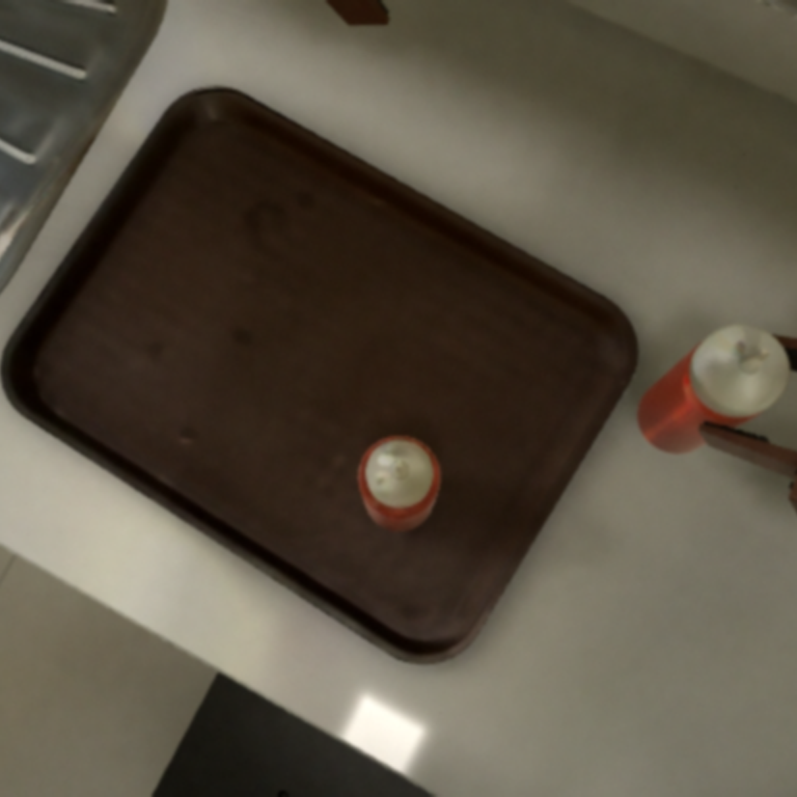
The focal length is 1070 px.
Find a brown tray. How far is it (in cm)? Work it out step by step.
Pixel: (293, 283)
Edges: (85, 227), (553, 509)
Apparent size = √((553 - 85)² + (509 - 227)²) = 546 px
True size ≈ 41.7 cm
Distance = focal length · true size / apparent size = 1070 · 41.7 / 546 = 81.7 cm
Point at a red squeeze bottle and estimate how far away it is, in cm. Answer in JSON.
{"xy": [663, 428], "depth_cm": 67.3}
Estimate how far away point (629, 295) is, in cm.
81.0
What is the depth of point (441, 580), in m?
0.778
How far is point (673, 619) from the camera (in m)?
0.764
